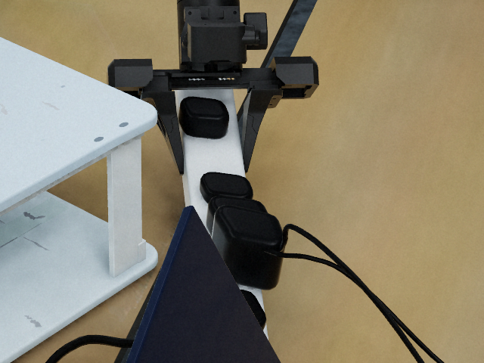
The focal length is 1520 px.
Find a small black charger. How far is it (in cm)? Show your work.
Position in the image: (199, 124)
Edges: (178, 115), (229, 120)
Size in the image = sqrt((229 - 178)^2 + (120 - 115)^2) = 51 px
Physical size: about 4.7 cm
Depth = focal length * physical size / size in the image = 1520 * 4.7 / 51 = 140.1 cm
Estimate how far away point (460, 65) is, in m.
1.66
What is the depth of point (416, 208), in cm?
141.8
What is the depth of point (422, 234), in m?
1.38
